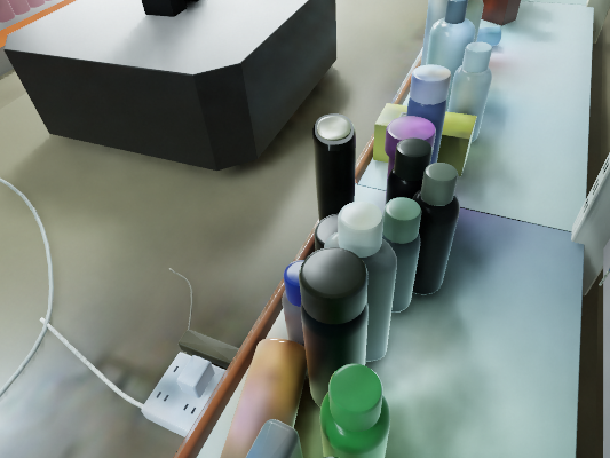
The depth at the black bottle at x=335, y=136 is 502 mm.
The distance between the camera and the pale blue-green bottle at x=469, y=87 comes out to 733 mm.
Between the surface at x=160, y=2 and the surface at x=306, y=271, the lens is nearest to the surface at x=306, y=271.
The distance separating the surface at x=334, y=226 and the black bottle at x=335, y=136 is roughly 100 mm.
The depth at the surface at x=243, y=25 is 910 mm.
